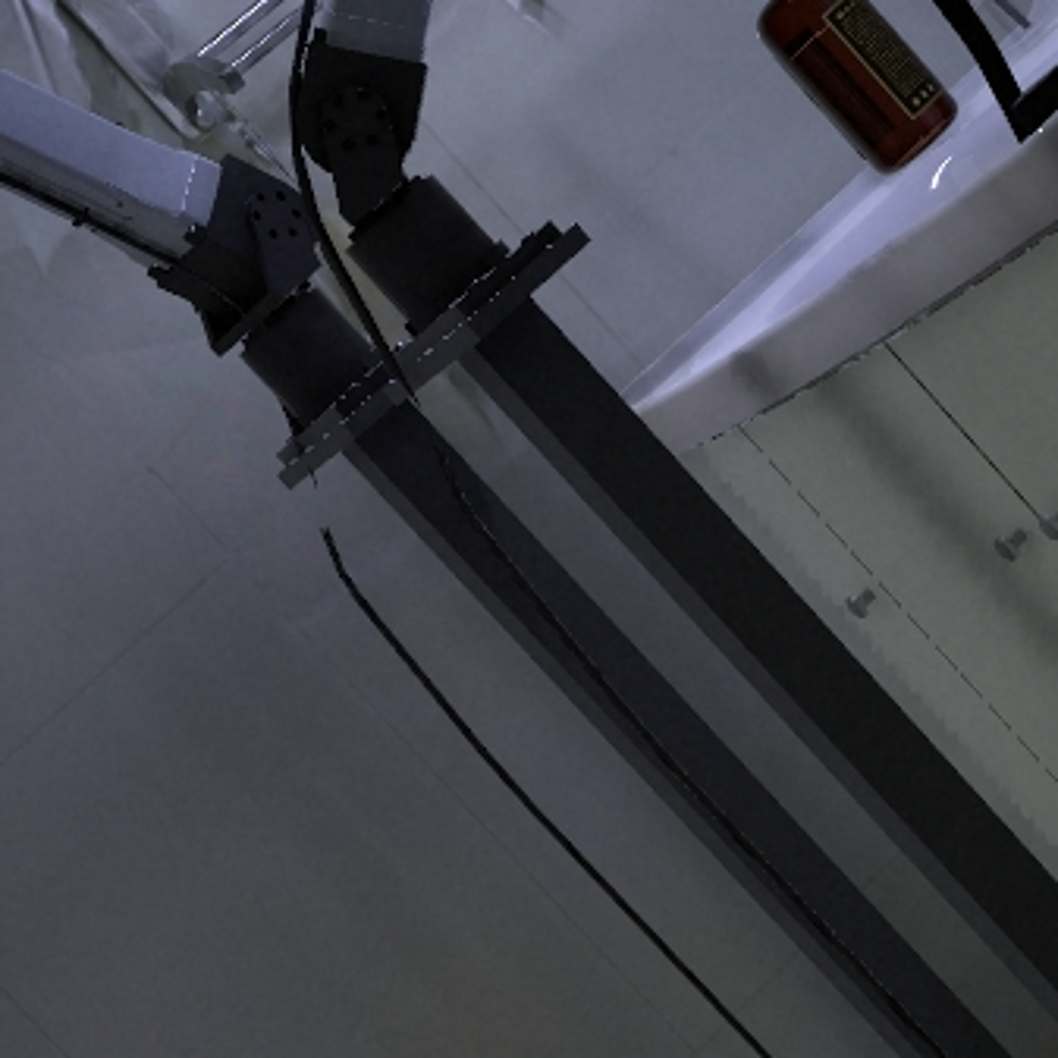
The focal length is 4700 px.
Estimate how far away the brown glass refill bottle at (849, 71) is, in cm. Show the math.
True size ≈ 6.9 cm
Edge pixels: (815, 103), (896, 31)
Size in pixels = √((896 − 815)² + (103 − 31)²) = 108 px
Distance from the camera = focal length × true size / size in pixels = 4700 × 6.9 / 108 = 300.3 cm
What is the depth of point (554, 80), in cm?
322.7
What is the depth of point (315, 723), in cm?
312.8
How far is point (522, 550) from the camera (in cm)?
280.2
